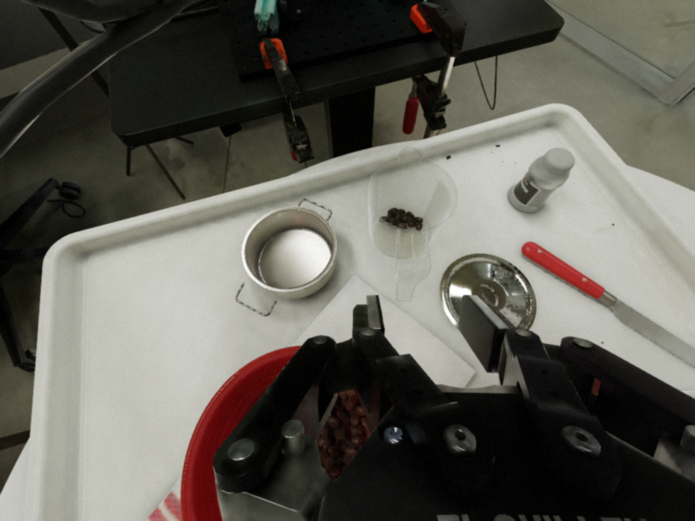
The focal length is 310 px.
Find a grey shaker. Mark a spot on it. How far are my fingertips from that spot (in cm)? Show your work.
Where the fingertips would meet: pixel (418, 311), depth: about 16.7 cm
Grey shaker: pixel (546, 168), depth: about 31.3 cm
Forward = object depth - fingertip depth = 31.3 - 16.7 = 14.6 cm
Right of the fingertips: about 16.2 cm
Down from the fingertips: about -12.1 cm
Distance = sqrt(forward^2 + right^2 + down^2) = sqrt(14.6^2 + 16.2^2 + (-12.1)^2) = 24.9 cm
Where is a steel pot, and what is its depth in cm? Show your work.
Pixel: (301, 267)
Edge pixels: (241, 258), (336, 242)
Size in pixels = sqrt((336 - 241)^2 + (258 - 242)^2) = 96 px
Real size: about 9.5 cm
Distance from the camera = focal length * real size / size in pixels = 310 * 9.5 / 96 = 30.7 cm
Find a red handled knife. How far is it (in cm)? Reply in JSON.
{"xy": [685, 352], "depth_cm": 29.5}
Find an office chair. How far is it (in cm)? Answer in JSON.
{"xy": [20, 218], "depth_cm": 108.6}
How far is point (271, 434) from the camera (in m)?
0.076
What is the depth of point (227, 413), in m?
0.243
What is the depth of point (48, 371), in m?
0.277
